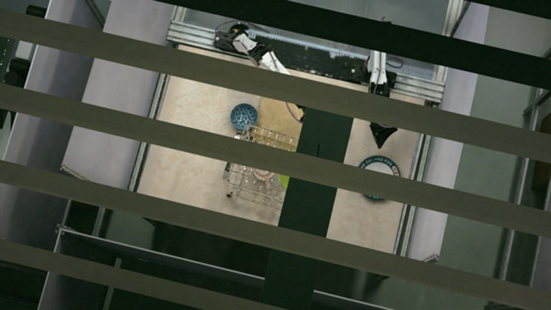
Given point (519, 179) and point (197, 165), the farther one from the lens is point (519, 179).
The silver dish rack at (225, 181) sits 3.73 metres from the camera.
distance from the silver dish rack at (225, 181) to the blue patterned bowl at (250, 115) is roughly 0.49 metres
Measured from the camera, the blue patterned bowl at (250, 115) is 4.13 metres away.
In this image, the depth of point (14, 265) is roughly 3.55 metres.
